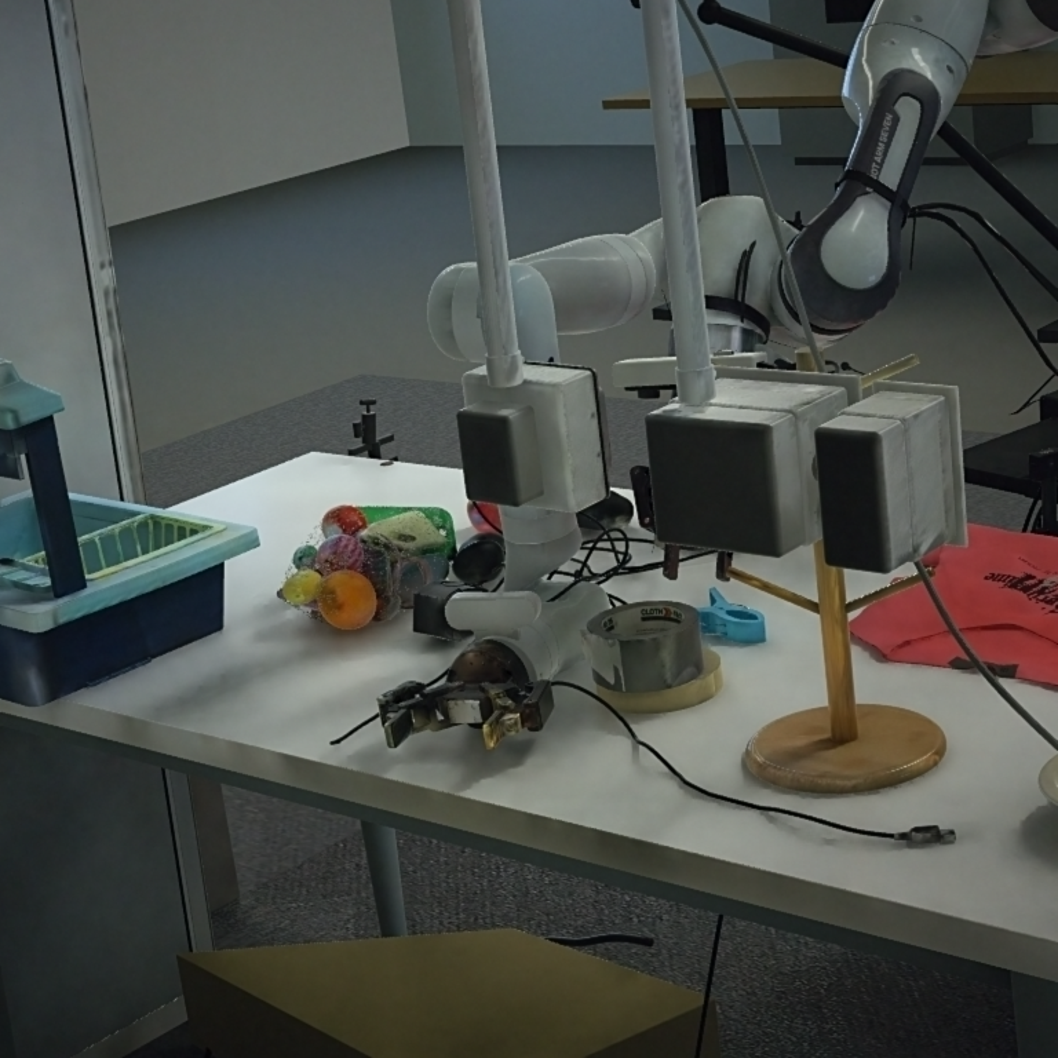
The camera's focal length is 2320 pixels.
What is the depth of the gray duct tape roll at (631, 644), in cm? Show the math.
True size ~ 10.7 cm
Edge pixels: (583, 655), (701, 638)
Size in pixels = sqrt((701 - 583)**2 + (655 - 638)**2) = 119 px
Distance = focal length * true size / size in pixels = 2320 * 10.7 / 119 = 208.6 cm
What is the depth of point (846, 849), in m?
1.770
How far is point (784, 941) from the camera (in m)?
3.185
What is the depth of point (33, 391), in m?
2.217
